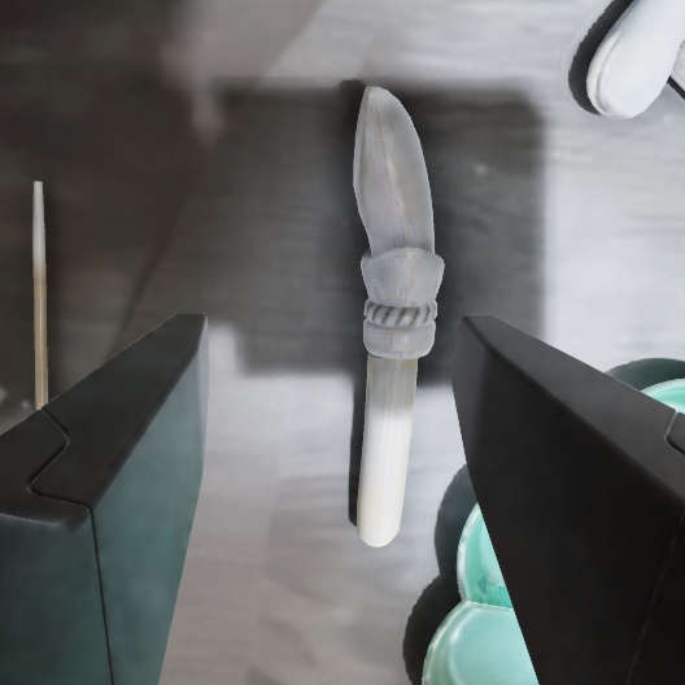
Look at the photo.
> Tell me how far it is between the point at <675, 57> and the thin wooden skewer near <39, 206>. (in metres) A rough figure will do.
about 0.14 metres
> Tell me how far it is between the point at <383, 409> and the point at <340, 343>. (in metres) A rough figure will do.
about 0.02 metres
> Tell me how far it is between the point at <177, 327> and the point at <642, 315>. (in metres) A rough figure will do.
about 0.13 metres
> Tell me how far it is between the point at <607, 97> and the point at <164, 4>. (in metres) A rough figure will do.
about 0.09 metres
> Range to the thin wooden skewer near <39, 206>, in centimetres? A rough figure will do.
about 17 centimetres
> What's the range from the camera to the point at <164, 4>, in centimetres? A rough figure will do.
about 17 centimetres
